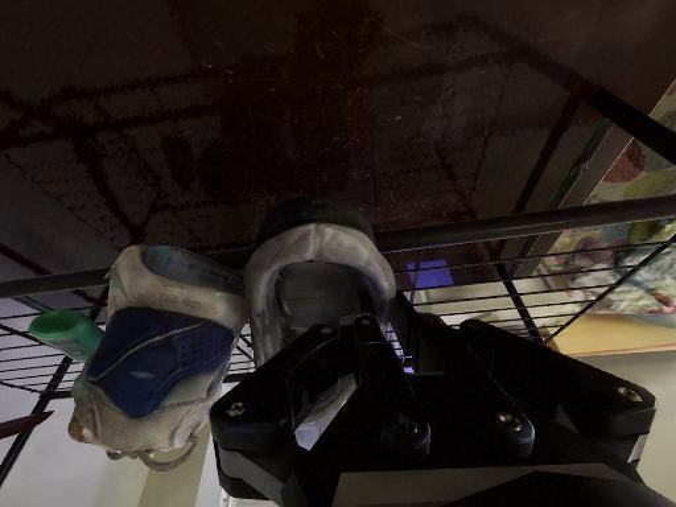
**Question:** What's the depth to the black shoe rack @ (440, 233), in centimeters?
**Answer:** around 18 cm

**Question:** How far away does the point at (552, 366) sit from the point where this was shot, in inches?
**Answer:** around 4 in

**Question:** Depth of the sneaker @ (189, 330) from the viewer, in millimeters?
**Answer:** around 142 mm

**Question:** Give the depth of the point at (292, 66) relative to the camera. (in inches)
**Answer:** around 9 in

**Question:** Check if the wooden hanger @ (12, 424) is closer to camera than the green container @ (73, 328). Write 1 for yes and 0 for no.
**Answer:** 0

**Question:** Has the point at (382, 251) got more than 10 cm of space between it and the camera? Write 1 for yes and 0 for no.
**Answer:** 1

